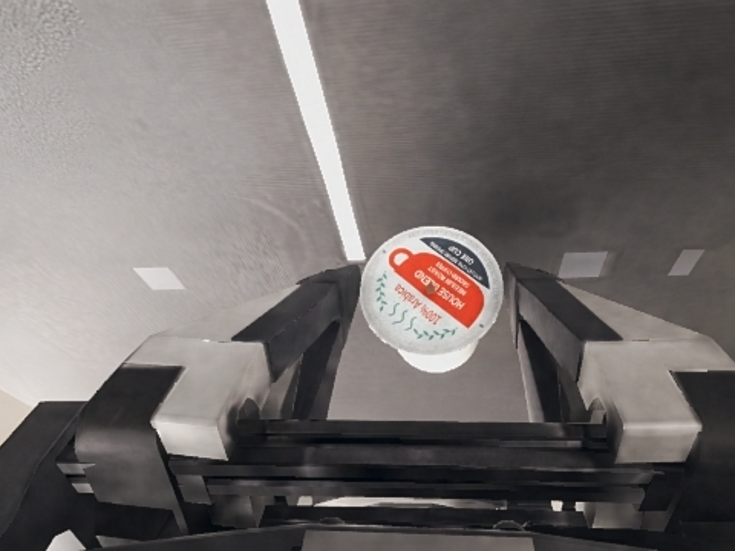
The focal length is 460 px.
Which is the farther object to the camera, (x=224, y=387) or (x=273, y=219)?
(x=273, y=219)

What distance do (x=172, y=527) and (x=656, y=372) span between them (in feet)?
0.306

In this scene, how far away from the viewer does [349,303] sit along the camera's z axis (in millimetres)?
153

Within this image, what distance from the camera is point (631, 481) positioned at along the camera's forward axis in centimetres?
7.4

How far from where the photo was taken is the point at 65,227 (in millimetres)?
229

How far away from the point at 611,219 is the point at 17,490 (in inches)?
8.07

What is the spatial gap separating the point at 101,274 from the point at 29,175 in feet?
0.226

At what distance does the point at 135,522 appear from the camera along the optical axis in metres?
0.090

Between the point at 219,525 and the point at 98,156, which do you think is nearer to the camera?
the point at 219,525

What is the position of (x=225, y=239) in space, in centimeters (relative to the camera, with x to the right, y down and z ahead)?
(-6.6, -1.7, 22.6)

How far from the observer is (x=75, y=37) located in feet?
0.501

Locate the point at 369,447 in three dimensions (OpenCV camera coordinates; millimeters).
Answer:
(1, 32, 85)

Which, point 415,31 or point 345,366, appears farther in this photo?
point 345,366

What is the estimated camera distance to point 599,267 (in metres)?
0.216

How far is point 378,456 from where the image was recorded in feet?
0.263

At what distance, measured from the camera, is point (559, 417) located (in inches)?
4.52

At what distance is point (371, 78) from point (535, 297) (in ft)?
0.293

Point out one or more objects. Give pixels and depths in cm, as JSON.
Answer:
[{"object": "white coffee capsule", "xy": [418, 270], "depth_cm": 16.5}]
